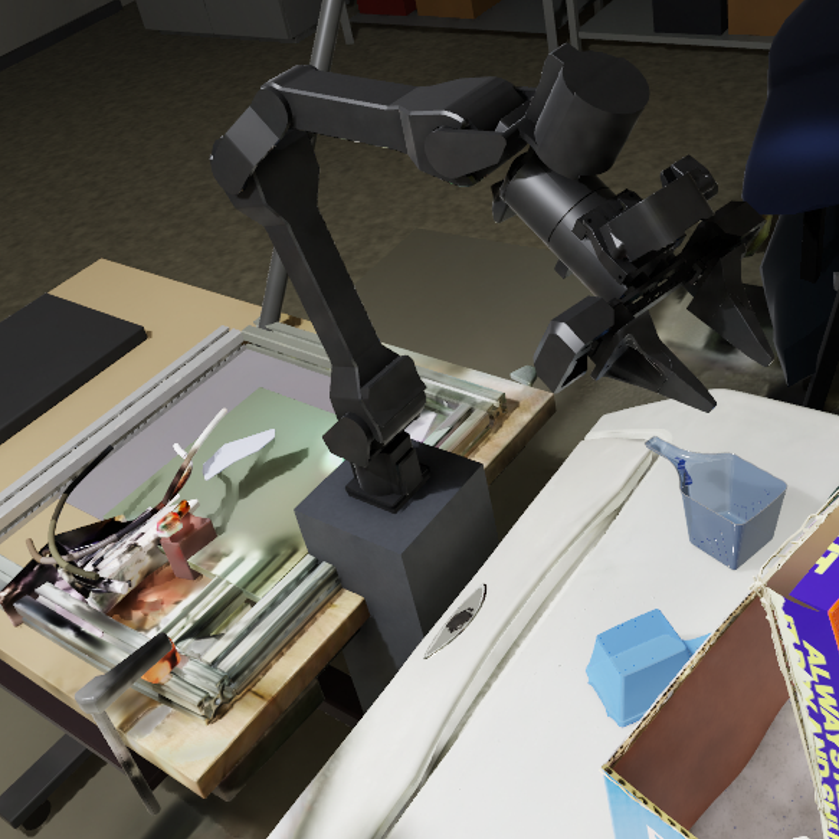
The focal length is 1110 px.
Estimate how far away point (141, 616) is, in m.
1.17
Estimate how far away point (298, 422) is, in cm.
134.6
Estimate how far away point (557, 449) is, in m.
2.44
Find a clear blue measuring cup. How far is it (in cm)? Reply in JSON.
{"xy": [749, 511], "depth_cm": 95.9}
